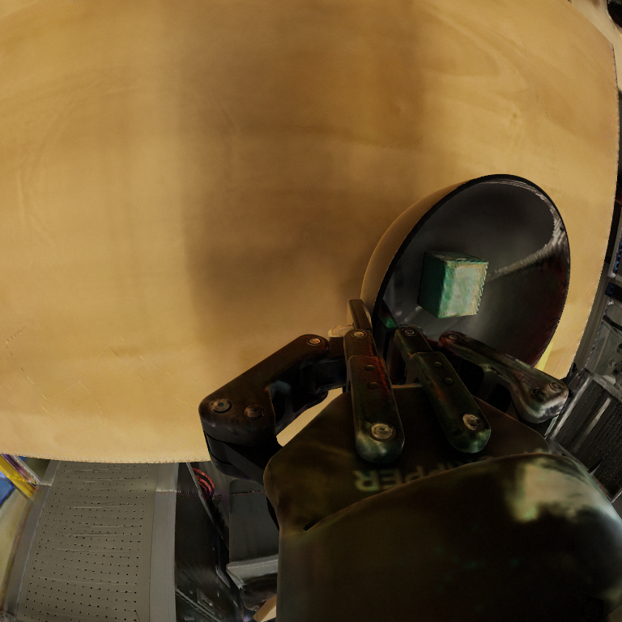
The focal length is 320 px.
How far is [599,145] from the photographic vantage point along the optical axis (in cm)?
26.4

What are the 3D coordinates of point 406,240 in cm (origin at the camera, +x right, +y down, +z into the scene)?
(4.2, -3.1, 13.4)

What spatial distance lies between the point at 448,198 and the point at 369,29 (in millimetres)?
173

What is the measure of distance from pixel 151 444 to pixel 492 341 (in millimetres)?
335

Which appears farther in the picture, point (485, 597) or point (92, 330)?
point (92, 330)

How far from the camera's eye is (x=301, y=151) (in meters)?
0.206

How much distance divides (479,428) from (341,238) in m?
0.192

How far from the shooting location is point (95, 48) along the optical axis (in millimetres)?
133

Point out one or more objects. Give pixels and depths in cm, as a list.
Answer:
- green block (449, 286): 19.0 cm

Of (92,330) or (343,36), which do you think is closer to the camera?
(343,36)

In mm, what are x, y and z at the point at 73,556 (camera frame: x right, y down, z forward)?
(-625, 646, 482)

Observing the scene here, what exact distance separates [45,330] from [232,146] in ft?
0.710

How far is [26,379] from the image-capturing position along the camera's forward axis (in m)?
0.214

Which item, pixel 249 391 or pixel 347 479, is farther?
pixel 249 391

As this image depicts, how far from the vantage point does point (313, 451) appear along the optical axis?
0.244 ft

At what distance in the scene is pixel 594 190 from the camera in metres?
0.290

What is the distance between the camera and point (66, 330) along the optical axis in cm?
21.1

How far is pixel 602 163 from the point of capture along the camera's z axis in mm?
276
